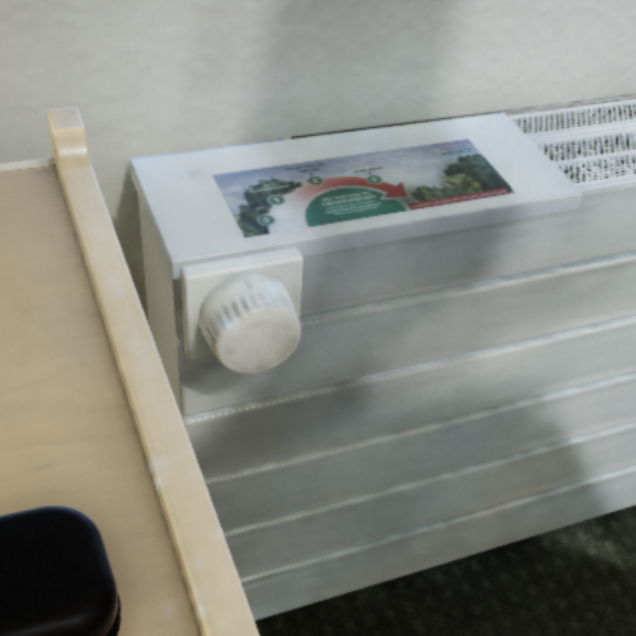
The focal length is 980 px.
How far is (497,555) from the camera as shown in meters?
1.208

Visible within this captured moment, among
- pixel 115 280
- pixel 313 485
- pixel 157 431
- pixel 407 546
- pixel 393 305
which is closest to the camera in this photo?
pixel 157 431

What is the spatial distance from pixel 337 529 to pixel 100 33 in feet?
1.529

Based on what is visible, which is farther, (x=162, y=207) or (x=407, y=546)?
(x=407, y=546)

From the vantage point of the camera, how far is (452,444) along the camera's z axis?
33.67 inches

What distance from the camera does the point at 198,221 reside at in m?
0.655

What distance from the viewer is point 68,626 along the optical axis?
31.2 centimetres

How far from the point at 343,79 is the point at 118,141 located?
0.555 ft

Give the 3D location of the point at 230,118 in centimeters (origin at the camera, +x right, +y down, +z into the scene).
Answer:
(-6.3, -14.4, 71.6)

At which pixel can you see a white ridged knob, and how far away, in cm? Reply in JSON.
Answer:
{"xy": [245, 334], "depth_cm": 61.7}

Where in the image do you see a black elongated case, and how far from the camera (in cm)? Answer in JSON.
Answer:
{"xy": [29, 623], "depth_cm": 30.9}

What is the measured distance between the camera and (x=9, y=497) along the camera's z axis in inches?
14.77

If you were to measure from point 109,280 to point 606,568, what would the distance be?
3.039ft

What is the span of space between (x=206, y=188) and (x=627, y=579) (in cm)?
79.9

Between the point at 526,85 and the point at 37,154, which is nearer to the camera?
the point at 37,154

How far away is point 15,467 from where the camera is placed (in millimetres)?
386

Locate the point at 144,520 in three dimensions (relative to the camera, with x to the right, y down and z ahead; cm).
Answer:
(-6.5, 7.6, 37.1)

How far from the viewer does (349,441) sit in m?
0.801

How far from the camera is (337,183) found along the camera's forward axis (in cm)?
69.8
